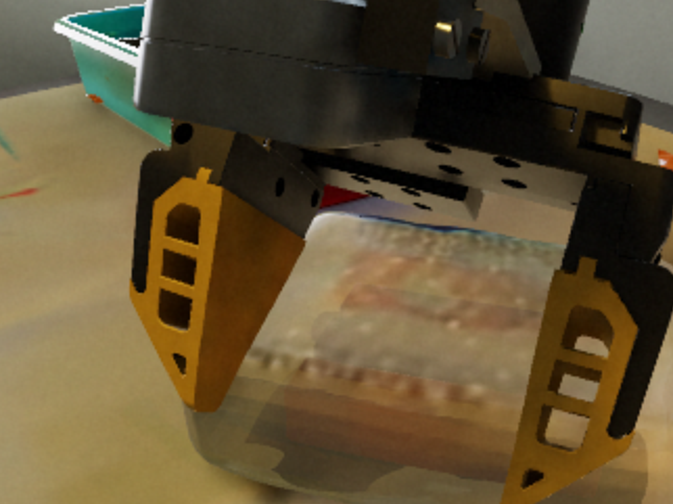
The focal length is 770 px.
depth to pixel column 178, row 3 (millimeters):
120
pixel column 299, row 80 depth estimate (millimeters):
113
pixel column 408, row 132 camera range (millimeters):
142
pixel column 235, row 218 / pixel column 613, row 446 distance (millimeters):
108
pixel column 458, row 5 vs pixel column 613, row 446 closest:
pixel column 458, row 5
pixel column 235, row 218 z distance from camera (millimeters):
198
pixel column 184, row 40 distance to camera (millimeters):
120
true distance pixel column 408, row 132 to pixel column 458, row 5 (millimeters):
33
